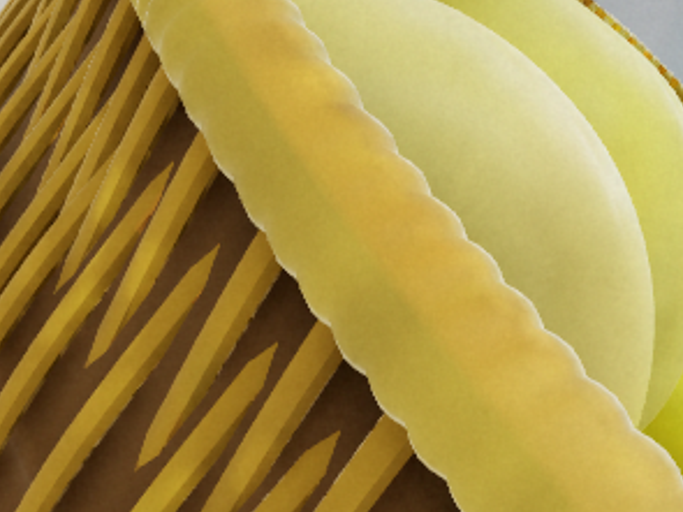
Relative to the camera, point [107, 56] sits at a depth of 79 mm.
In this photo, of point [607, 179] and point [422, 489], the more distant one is point [607, 179].
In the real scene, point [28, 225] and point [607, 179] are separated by 53 mm, point to point.
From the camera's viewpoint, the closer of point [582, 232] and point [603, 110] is point [582, 232].
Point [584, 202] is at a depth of 103 mm.
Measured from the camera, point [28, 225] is 84 mm away.
